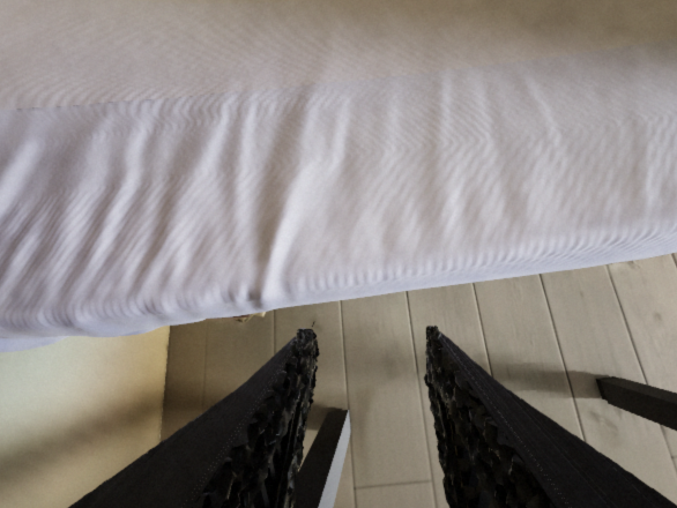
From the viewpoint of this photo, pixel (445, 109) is 0.190m away.
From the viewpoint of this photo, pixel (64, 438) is 0.501m away.
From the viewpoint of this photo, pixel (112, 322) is 0.203m away.
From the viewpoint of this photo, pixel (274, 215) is 0.184m away.
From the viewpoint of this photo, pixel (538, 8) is 0.205m away.
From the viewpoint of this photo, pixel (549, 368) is 0.571m away.
